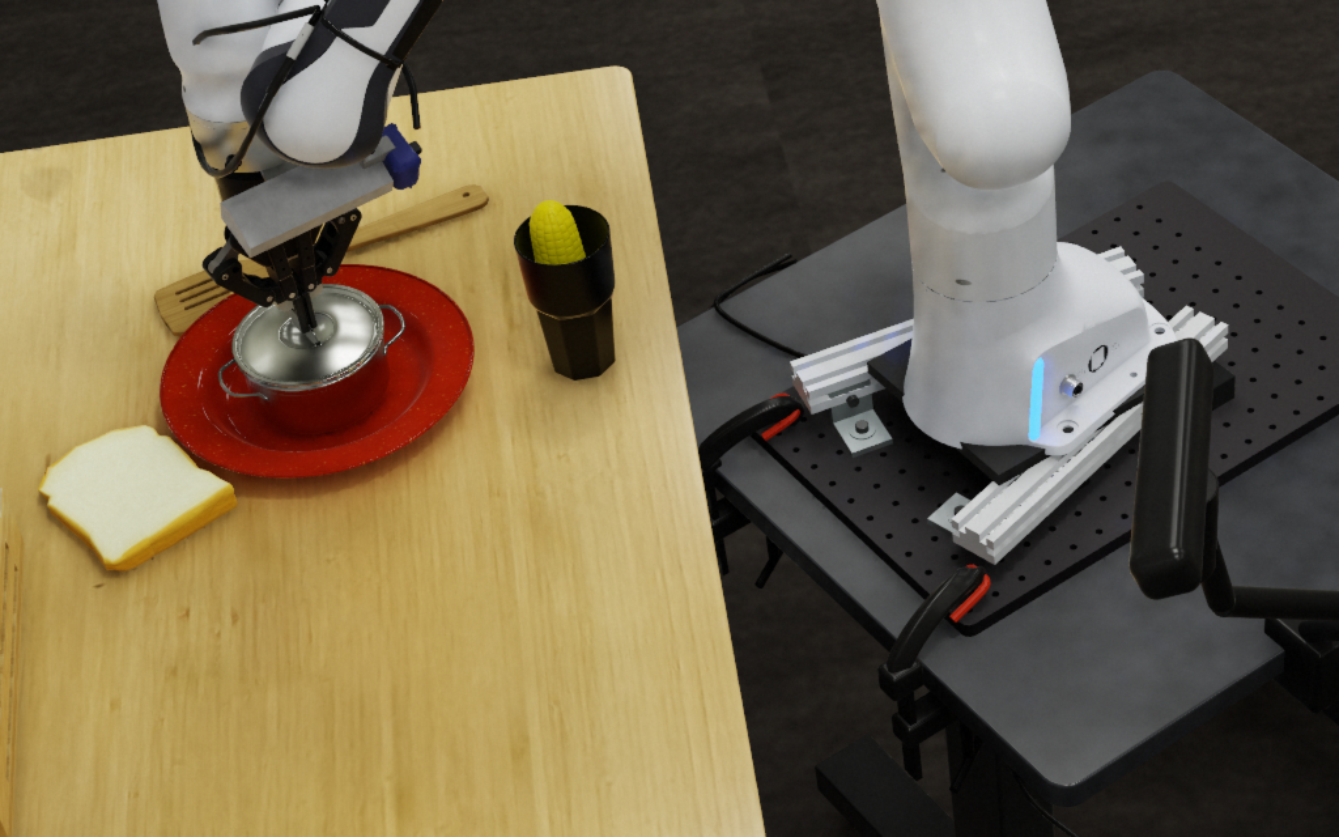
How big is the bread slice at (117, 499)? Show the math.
True size ≈ 10.7 cm
Edge pixels: (69, 529), (189, 456)
Size in the image = sqrt((189 - 69)^2 + (529 - 456)^2) = 140 px
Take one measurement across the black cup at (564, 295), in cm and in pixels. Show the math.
True size ≈ 6.7 cm
Edge pixels: (531, 304), (614, 282)
Size in the image = sqrt((614 - 531)^2 + (304 - 282)^2) = 86 px
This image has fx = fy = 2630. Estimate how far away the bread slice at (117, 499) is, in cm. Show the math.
Distance = focal length * true size / size in the image = 2630 * 10.7 / 140 = 201.0 cm
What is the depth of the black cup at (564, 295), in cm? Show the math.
Distance = focal length * true size / size in the image = 2630 * 6.7 / 86 = 204.9 cm
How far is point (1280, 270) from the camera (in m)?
2.232
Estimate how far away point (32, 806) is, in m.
1.846
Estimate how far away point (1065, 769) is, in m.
1.896
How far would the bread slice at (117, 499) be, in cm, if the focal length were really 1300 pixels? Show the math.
Distance = focal length * true size / size in the image = 1300 * 10.7 / 140 = 99.4 cm
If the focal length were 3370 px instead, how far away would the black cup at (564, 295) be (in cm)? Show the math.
Distance = focal length * true size / size in the image = 3370 * 6.7 / 86 = 262.5 cm
